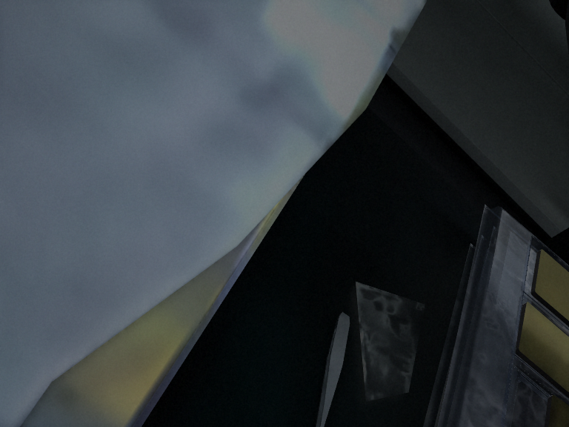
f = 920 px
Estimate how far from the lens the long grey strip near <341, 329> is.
665 mm
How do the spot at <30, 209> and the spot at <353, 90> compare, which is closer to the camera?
the spot at <30, 209>
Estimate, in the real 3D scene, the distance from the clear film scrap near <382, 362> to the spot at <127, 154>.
286 mm
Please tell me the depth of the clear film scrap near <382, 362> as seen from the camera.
674 mm
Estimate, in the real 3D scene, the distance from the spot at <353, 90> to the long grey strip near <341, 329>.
171 mm
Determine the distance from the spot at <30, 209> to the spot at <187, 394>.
187 mm
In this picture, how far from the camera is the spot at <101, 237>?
443 mm
